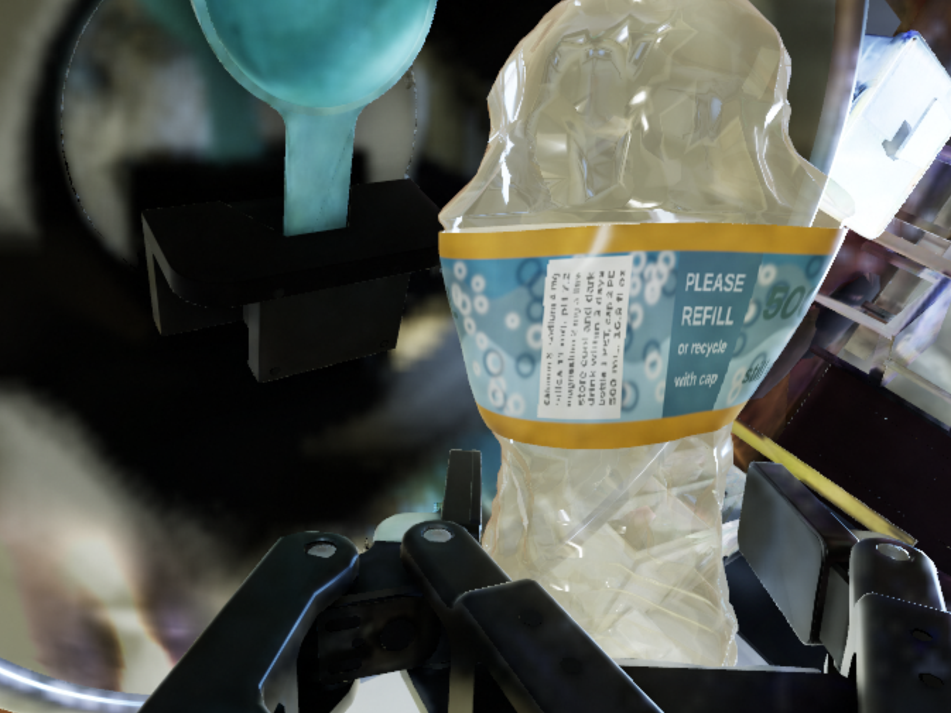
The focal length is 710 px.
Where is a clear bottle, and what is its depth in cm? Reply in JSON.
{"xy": [649, 252], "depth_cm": 12.2}
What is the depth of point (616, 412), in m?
0.127
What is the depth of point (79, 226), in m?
0.229
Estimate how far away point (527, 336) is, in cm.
12.7
